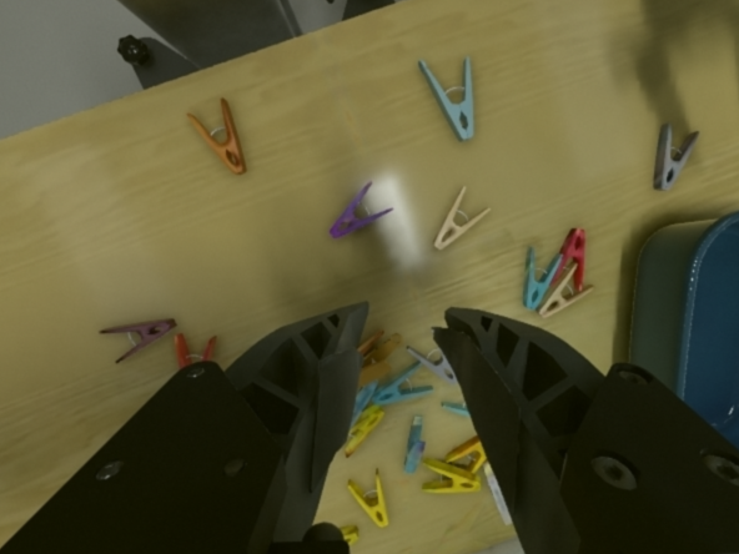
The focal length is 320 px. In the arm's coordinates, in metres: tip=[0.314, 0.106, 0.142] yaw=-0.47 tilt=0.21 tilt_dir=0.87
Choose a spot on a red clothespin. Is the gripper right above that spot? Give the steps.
Red clothespin: at (574, 250)
Spot straight below the gripper: (390, 264)
Offset right in the image ≈ 0.160 m
Offset up in the image ≈ 0.015 m
Image right, in the arm's axes = (cos(yaw), sin(yaw)) = (cos(-0.47), sin(-0.47)) = (0.892, -0.453)
Image up, in the arm's axes = (-sin(yaw), cos(yaw)) = (0.453, 0.892)
Move = offset right * image right + offset up * image up = 0.160 * (0.892, -0.453) + 0.015 * (0.453, 0.892) = (0.150, -0.059) m
Target = tip + move = (0.314, 0.106) + (0.150, -0.059) = (0.464, 0.047) m
Length of the move = sqrt(0.150^2 + (-0.059)^2) = 0.161 m
Lined up (within 0.02 m)? 0.161 >= 0.02, so no
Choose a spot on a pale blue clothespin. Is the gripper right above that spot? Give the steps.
Pale blue clothespin: at (452, 116)
Spot straight below the gripper: (390, 264)
Offset right in the image ≈ 0.048 m
Offset up in the image ≈ 0.121 m
Image right, in the arm's axes = (cos(yaw), sin(yaw)) = (cos(-0.47), sin(-0.47)) = (0.892, -0.453)
Image up, in the arm's axes = (-sin(yaw), cos(yaw)) = (0.453, 0.892)
Move = offset right * image right + offset up * image up = 0.048 * (0.892, -0.453) + 0.121 * (0.453, 0.892) = (0.098, 0.086) m
Target = tip + move = (0.314, 0.106) + (0.098, 0.086) = (0.412, 0.192) m
Length of the move = sqrt(0.098^2 + 0.086^2) = 0.130 m
Lined up (within 0.02 m)? 0.130 >= 0.02, so no
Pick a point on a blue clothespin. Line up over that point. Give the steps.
Blue clothespin: at (539, 286)
Spot straight below the gripper: (390, 264)
Offset right in the image ≈ 0.132 m
Offset up in the image ≈ -0.017 m
Image right, in the arm's axes = (cos(yaw), sin(yaw)) = (cos(-0.47), sin(-0.47)) = (0.892, -0.453)
Image up, in the arm's axes = (-sin(yaw), cos(yaw)) = (0.453, 0.892)
Move = offset right * image right + offset up * image up = 0.132 * (0.892, -0.453) + (-0.017) * (0.453, 0.892) = (0.110, -0.075) m
Target = tip + move = (0.314, 0.106) + (0.110, -0.075) = (0.424, 0.031) m
Length of the move = sqrt(0.110^2 + (-0.075)^2) = 0.133 m
Lined up before moving (within 0.02 m)? 0.133 >= 0.02, so no
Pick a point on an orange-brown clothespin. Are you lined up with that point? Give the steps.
Orange-brown clothespin: at (231, 150)
Spot straight below the gripper: (390, 264)
Offset right in the image ≈ -0.124 m
Offset up in the image ≈ 0.090 m
Image right, in the arm's axes = (cos(yaw), sin(yaw)) = (cos(-0.47), sin(-0.47)) = (0.892, -0.453)
Image up, in the arm's axes = (-sin(yaw), cos(yaw)) = (0.453, 0.892)
Move = offset right * image right + offset up * image up = -0.124 * (0.892, -0.453) + 0.090 * (0.453, 0.892) = (-0.070, 0.136) m
Target = tip + move = (0.314, 0.106) + (-0.070, 0.136) = (0.244, 0.242) m
Length of the move = sqrt((-0.070)^2 + 0.136^2) = 0.153 m
Lined up (within 0.02 m)? 0.153 >= 0.02, so no
